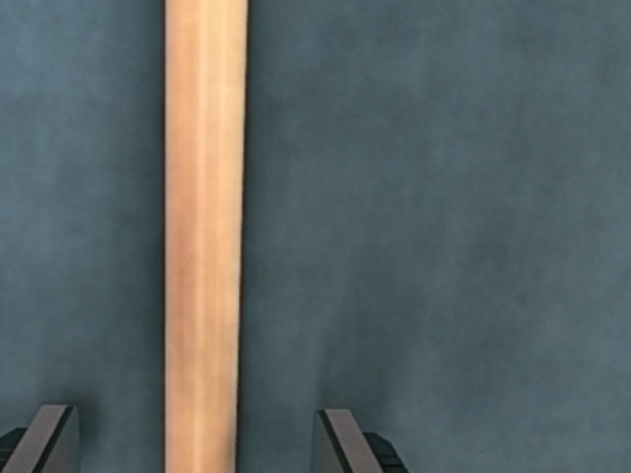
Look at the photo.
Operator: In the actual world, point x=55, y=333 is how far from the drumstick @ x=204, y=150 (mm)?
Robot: Roughly 53mm.
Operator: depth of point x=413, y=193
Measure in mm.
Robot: Depth: 158mm.
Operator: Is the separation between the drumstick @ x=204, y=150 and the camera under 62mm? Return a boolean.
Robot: false
